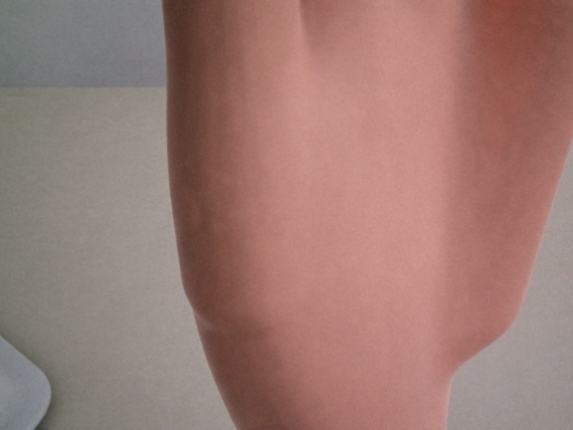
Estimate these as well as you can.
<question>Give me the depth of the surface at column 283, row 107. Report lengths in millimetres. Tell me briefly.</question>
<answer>About 77 mm.</answer>
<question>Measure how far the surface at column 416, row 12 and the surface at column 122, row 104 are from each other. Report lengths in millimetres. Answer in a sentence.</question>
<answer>I get 481 mm.</answer>
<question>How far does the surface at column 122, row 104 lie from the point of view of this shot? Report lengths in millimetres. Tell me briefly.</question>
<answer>Close to 553 mm.</answer>
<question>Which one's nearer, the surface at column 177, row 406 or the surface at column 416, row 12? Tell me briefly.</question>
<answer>The surface at column 416, row 12, I think.</answer>
